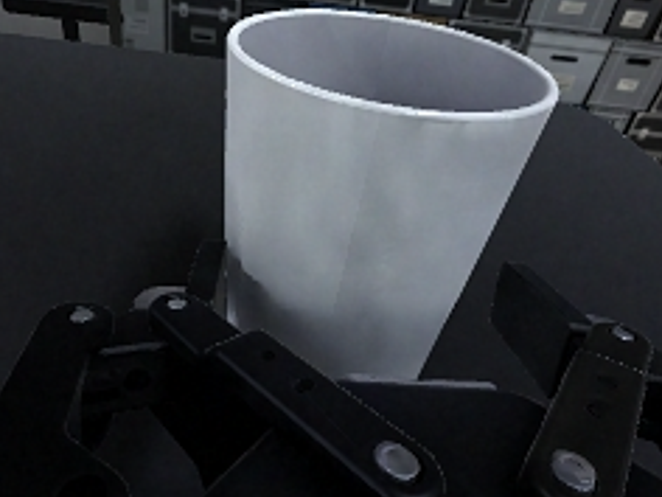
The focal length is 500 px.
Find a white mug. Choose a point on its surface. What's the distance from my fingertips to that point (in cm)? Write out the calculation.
Where the fingertips would meet: pixel (355, 261), depth ~ 17.0 cm
White mug: pixel (346, 122), depth ~ 10.0 cm
Forward = object depth - fingertip depth = 10.0 - 17.0 = -7.0 cm
Right of the fingertips ~ -1.2 cm
Down from the fingertips ~ -3.7 cm
Straight-line distance = sqrt(forward**2 + right**2 + down**2) = sqrt((-7.0)**2 + (-1.2)**2 + (-3.7)**2) = 8.0 cm
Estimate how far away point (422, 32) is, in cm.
16.3
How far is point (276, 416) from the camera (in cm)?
7.8
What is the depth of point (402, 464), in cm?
6.7
